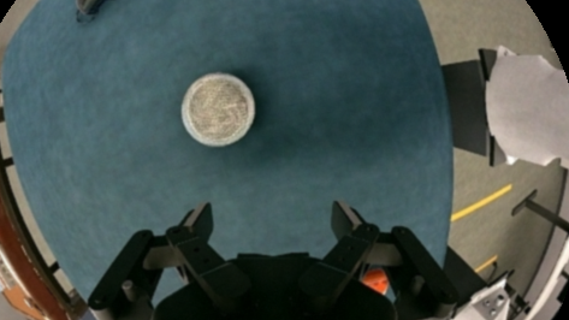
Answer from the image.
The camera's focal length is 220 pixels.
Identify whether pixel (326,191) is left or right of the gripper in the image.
For alignment with pixel (326,191), the direction of travel is right.
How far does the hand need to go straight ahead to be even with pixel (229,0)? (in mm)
The fingertips would come level with pixel (229,0) after a forward move of 64 mm.
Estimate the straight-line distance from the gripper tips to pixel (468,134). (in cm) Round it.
Pixel (468,134) lies roughly 33 cm from the fingertips.
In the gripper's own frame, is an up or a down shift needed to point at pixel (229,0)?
To aim directly at pixel (229,0), the end effector must shift, in its own frame, up.
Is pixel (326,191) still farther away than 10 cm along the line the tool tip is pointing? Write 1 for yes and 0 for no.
0
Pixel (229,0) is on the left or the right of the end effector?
To line up with pixel (229,0), the gripper must shift left.
